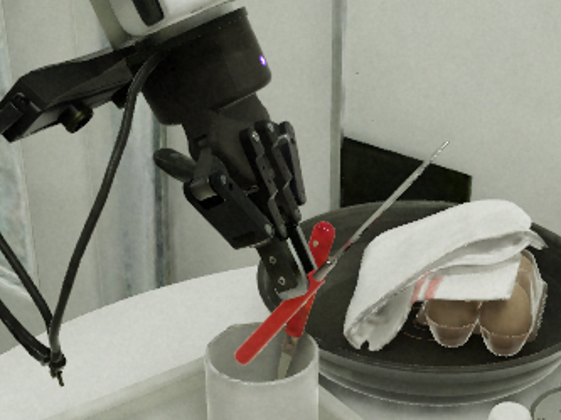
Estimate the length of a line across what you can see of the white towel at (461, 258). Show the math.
Actual size: about 18.0 cm
Edges: (350, 303), (532, 231)
Apparent size = sqrt((532 - 350)^2 + (303 - 231)^2) = 196 px
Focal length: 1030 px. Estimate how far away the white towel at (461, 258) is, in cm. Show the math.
Depth = focal length * actual size / apparent size = 1030 * 18.0 / 196 = 94.6 cm
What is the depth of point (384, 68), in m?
1.303
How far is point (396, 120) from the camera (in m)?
1.320
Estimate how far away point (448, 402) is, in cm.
83.5
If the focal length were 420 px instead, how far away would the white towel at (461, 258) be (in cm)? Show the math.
Depth = focal length * actual size / apparent size = 420 * 18.0 / 196 = 38.6 cm
